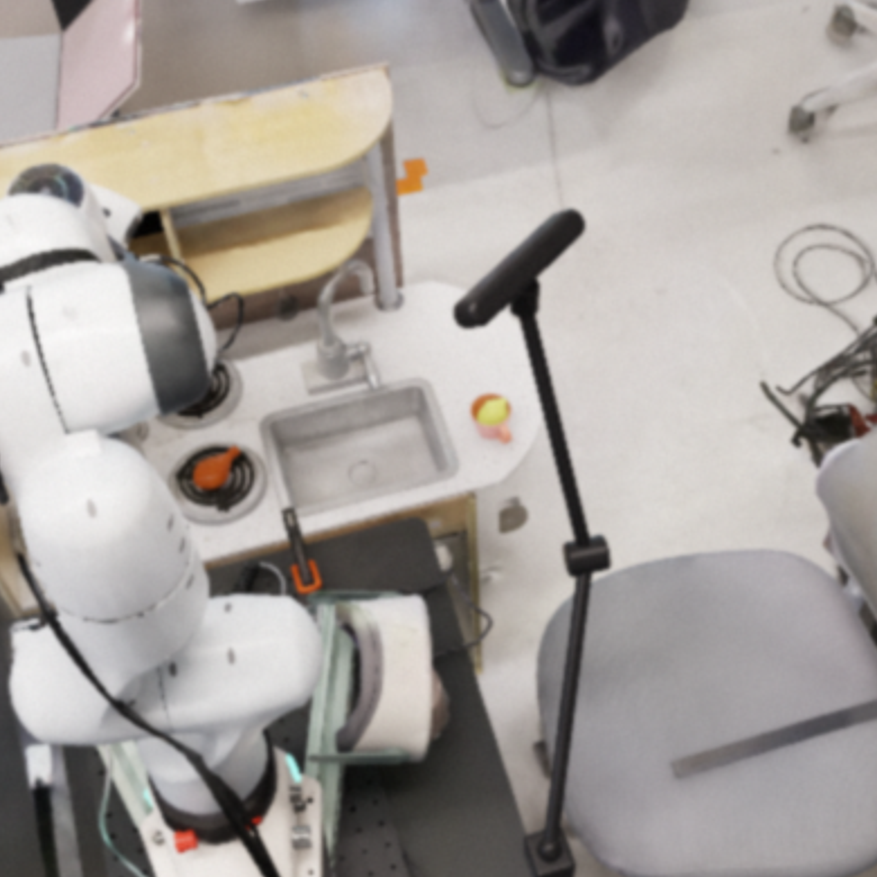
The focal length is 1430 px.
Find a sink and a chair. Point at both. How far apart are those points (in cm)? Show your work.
Sink: pixel (347, 428), depth ≈ 208.0 cm
Chair: pixel (770, 653), depth ≈ 193.7 cm
Gap across the image ≈ 67.1 cm
Depth gap = 208.0 - 193.7 = 14.3 cm
Distance = √(gap across the image² + depth gap²) = √(67.1² + 14.3²) = 68.6 cm
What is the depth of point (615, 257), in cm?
295.4
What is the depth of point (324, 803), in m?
1.511
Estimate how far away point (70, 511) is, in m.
0.941
